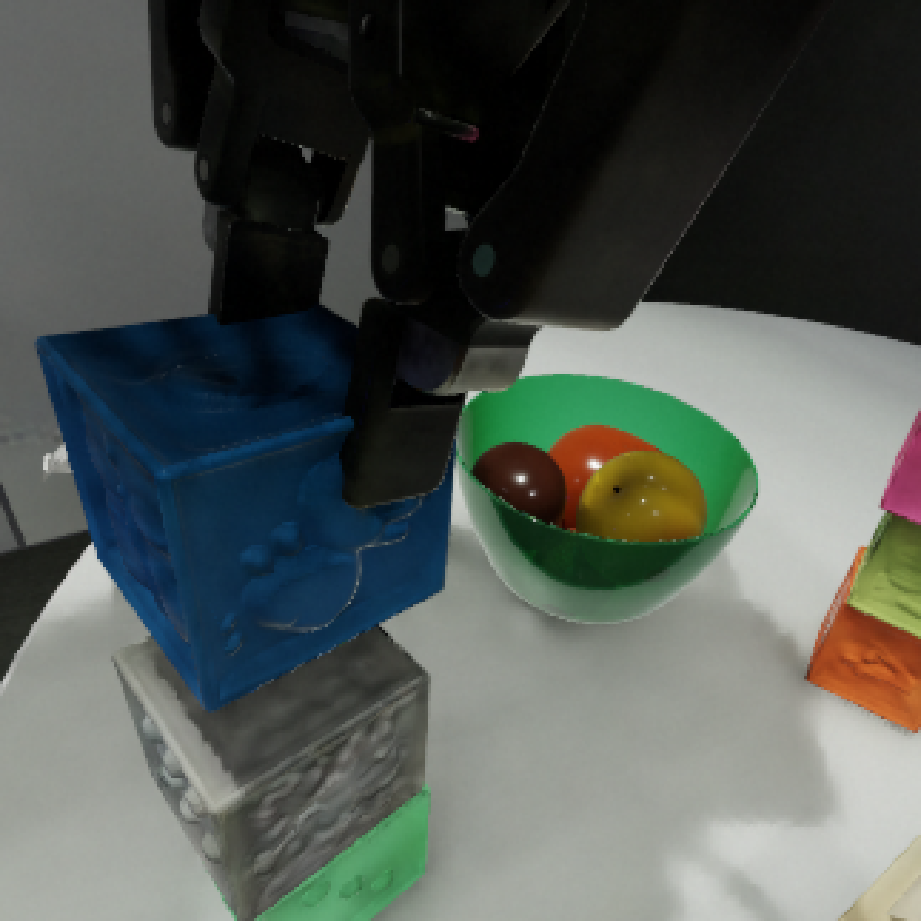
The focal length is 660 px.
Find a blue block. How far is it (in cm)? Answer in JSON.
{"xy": [226, 591], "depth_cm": 11.2}
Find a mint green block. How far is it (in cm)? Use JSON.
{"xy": [346, 891], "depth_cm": 19.6}
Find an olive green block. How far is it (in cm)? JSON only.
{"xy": [911, 591], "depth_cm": 28.3}
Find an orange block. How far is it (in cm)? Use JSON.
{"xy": [908, 682], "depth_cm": 30.4}
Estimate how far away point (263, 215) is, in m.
0.14
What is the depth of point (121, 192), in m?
1.10
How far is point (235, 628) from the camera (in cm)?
11.7
